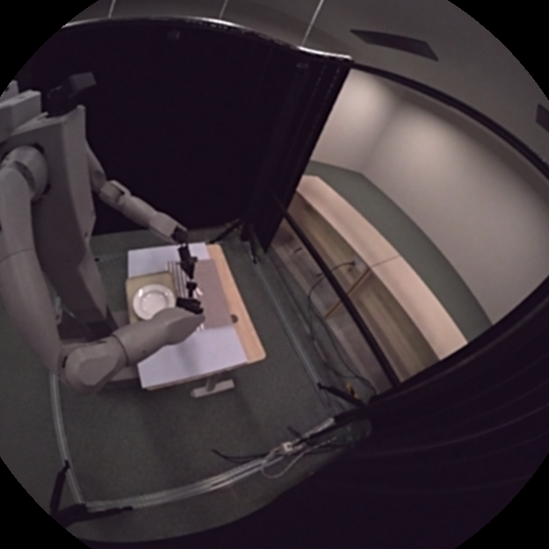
- How far is the spot at pixel (205, 288) from where the picture was taken? Reply in plain English.
- The z-distance from the camera to the spot at pixel (205, 288) is 1.16 meters.
- What's the camera-distance offset of the spot at pixel (104, 257) beyond the spot at pixel (215, 94)? Reply in plain English.
- The front-to-back separation from the spot at pixel (215, 94) back to the spot at pixel (104, 257) is 0.39 meters.
- Which is the closer of the two, the spot at pixel (463, 447) or the spot at pixel (134, 146)? Reply in plain English.
- The spot at pixel (463, 447) and the spot at pixel (134, 146) differ in depth, and the closer of them is the spot at pixel (463, 447).
- Tell me if the spot at pixel (249, 112) is nearer to the camera than 3 meters.
- Yes.
- The spot at pixel (268, 380) — depth? Reply in plain English.
- From the viewpoint of this photo, the spot at pixel (268, 380) is 1.61 meters away.
- How far off is the spot at pixel (205, 288) from the spot at pixel (134, 146)? Reply in plain English.
- Taking depth into account, the spot at pixel (134, 146) and the spot at pixel (205, 288) are 1.47 meters apart.
- What is the true 3D distance from the spot at pixel (104, 257) to the spot at pixel (249, 112)? Reply in plain English.
- distance from the spot at pixel (104, 257) to the spot at pixel (249, 112) is roughly 1.95 meters
